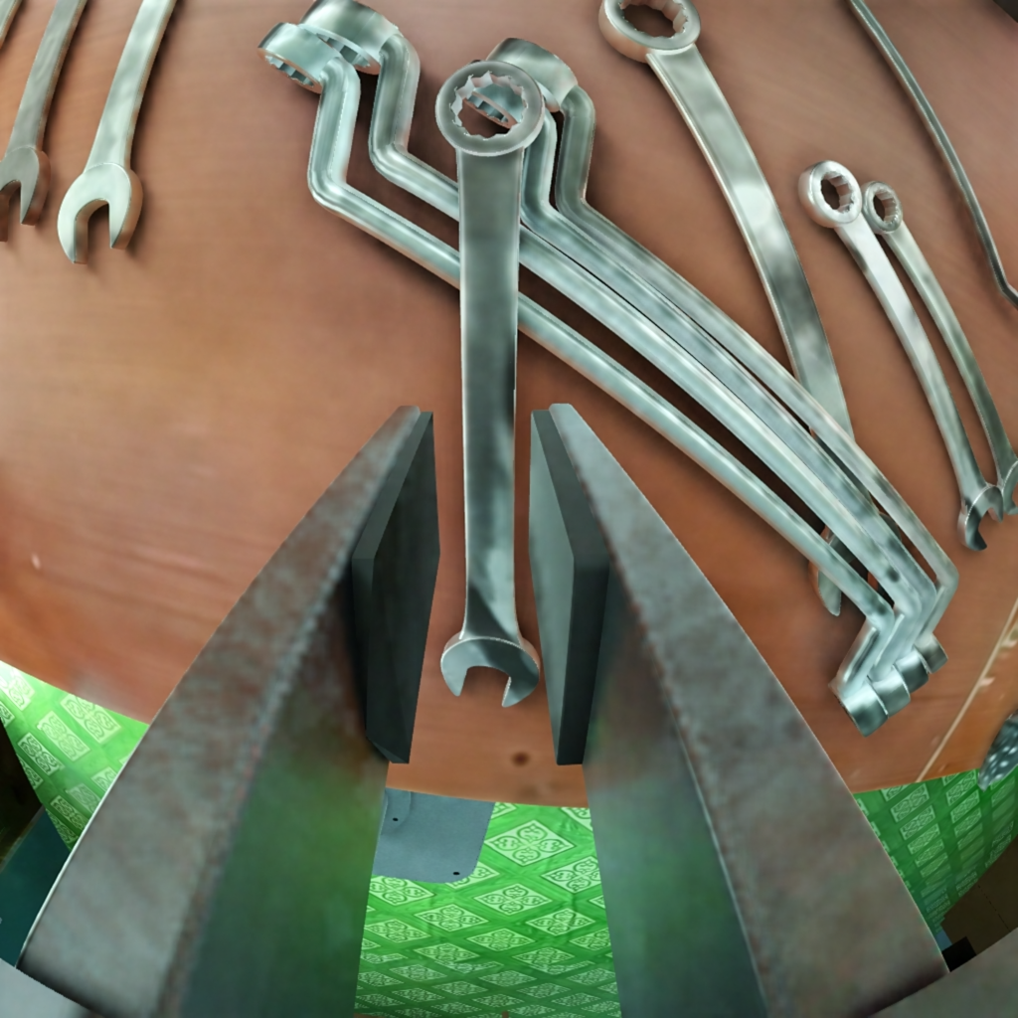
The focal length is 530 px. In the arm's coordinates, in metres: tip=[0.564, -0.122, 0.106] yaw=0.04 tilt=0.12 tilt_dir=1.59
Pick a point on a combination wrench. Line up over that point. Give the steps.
Combination wrench: pixel (488, 433)
Where the gripper would land: (485, 468)
Error right in the image ≈ 0.001 m
Error up in the image ≈ 0.007 m
Image right, in the arm's axes = (cos(yaw), sin(yaw)) = (cos(0.04), sin(0.04)) = (0.999, 0.040)
Image up, in the arm's axes = (-sin(yaw), cos(yaw)) = (-0.040, 0.999)
Move = error right * image right + error up * image up = 0.001 * (0.999, 0.040) + 0.007 * (-0.040, 0.999) = (0.001, 0.007) m
Target = tip + move = (0.564, -0.122) + (0.001, 0.007) = (0.565, -0.115) m
Distance to move = sqrt(0.001^2 + 0.007^2) = 0.007 m
Lined up before the move (within 0.02 m)? 0.007 < 0.02, so yes
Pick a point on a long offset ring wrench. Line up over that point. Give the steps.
Long offset ring wrench: pixel (620, 319)
Where the gripper would land: (485, 468)
Error right in the image ≈ 0.027 m
Error up in the image ≈ 0.030 m
Image right, in the arm's axes = (cos(yaw), sin(yaw)) = (cos(0.04), sin(0.04)) = (0.999, 0.040)
Image up, in the arm's axes = (-sin(yaw), cos(yaw)) = (-0.040, 0.999)
Move = error right * image right + error up * image up = 0.027 * (0.999, 0.040) + 0.030 * (-0.040, 0.999) = (0.026, 0.031) m
Target = tip + move = (0.564, -0.122) + (0.026, 0.031) = (0.590, -0.091) m
Distance to move = sqrt(0.026^2 + 0.031^2) = 0.040 m
Lined up before the move (within 0.02 m)? 0.040 >= 0.02, so no
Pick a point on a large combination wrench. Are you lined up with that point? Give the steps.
Large combination wrench: pixel (815, 358)
Where the gripper would land: (485, 468)
Error right in the image ≈ 0.081 m
Error up in the image ≈ 0.026 m
Image right, in the arm's axes = (cos(yaw), sin(yaw)) = (cos(0.04), sin(0.04)) = (0.999, 0.040)
Image up, in the arm's axes = (-sin(yaw), cos(yaw)) = (-0.040, 0.999)
Move = error right * image right + error up * image up = 0.081 * (0.999, 0.040) + 0.026 * (-0.040, 0.999) = (0.080, 0.029) m
Target = tip + move = (0.564, -0.122) + (0.080, 0.029) = (0.644, -0.093) m
Distance to move = sqrt(0.080^2 + 0.029^2) = 0.085 m
Lined up (within 0.02 m)? 0.085 >= 0.02, so no
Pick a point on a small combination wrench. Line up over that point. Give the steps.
Small combination wrench: pixel (891, 225)
Where the gripper would land: (485, 468)
Error right in the image ≈ 0.108 m
Error up in the image ≈ 0.066 m
Image right, in the arm's axes = (cos(yaw), sin(yaw)) = (cos(0.04), sin(0.04)) = (0.999, 0.040)
Image up, in the arm's axes = (-sin(yaw), cos(yaw)) = (-0.040, 0.999)
Move = error right * image right + error up * image up = 0.108 * (0.999, 0.040) + 0.066 * (-0.040, 0.999) = (0.105, 0.070) m
Target = tip + move = (0.564, -0.122) + (0.105, 0.070) = (0.669, -0.052) m
Distance to move = sqrt(0.105^2 + 0.070^2) = 0.126 m
Lined up before the move (within 0.02 m)? 0.126 >= 0.02, so no
